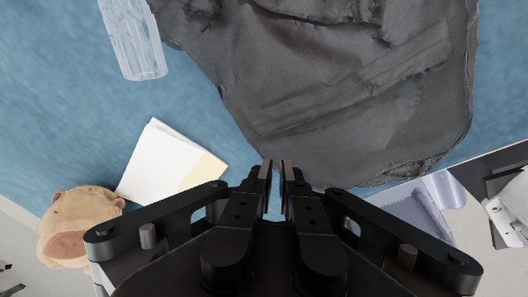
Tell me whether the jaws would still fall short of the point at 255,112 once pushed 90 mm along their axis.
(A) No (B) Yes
B
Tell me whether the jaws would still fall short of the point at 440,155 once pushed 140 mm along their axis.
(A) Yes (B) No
A
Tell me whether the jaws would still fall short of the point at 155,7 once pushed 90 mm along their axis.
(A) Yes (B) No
A
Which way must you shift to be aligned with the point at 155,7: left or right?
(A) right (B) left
B
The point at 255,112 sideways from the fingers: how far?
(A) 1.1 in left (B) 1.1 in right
A
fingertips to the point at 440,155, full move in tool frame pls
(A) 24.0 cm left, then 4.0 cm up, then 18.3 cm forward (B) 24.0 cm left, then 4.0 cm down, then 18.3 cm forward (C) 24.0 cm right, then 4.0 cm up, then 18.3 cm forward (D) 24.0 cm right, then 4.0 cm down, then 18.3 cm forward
D
